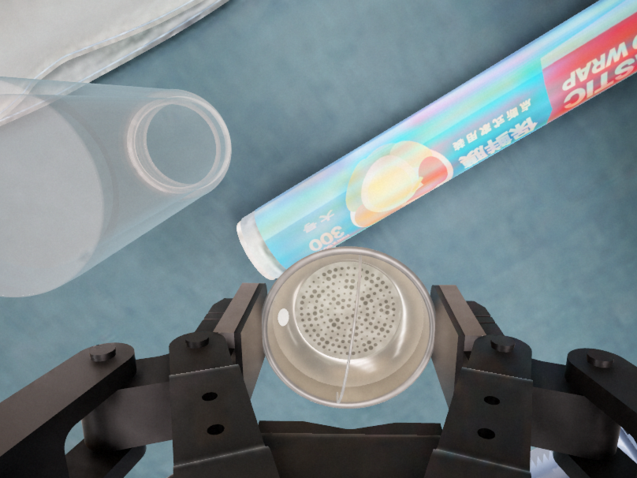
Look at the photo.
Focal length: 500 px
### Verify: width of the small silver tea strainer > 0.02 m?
yep

